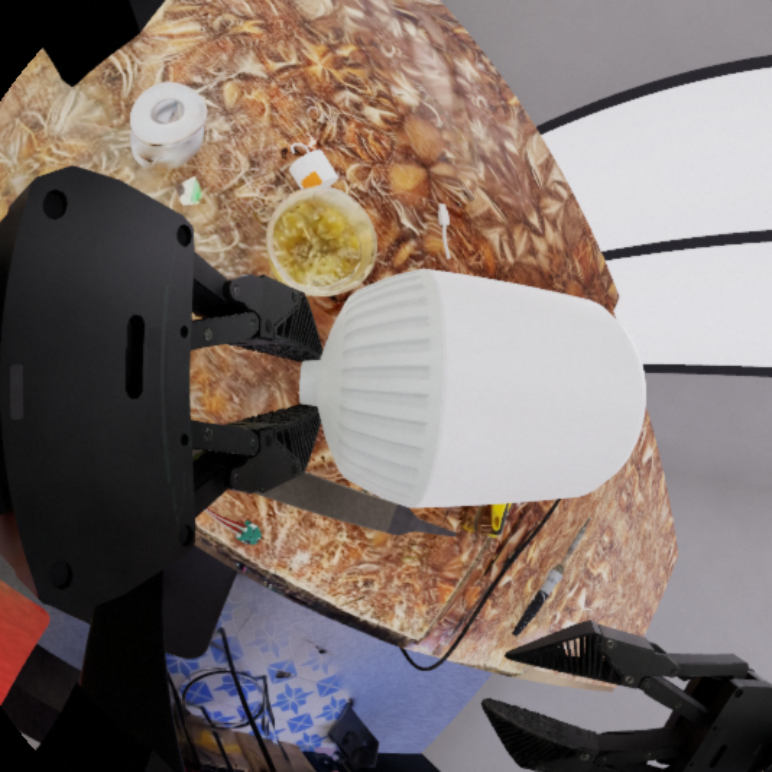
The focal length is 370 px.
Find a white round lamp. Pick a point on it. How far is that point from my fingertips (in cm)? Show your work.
Where the fingertips would meet: pixel (313, 383), depth ≈ 20.1 cm
White round lamp: pixel (432, 427), depth ≈ 13.7 cm
Forward = object depth - fingertip depth = 13.7 - 20.1 = -6.4 cm
Right of the fingertips ≈ 6.9 cm
Down from the fingertips ≈ 2.1 cm
Total distance = √(forward² + right² + down²) = √((-6.4)² + 6.9² + 2.1²) = 9.6 cm
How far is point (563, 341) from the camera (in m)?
0.155
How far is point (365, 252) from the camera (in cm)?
22.5
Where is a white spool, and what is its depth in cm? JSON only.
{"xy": [159, 130], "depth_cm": 12.4}
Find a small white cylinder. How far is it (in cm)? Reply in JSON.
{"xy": [314, 164], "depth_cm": 19.4}
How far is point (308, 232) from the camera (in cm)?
20.5
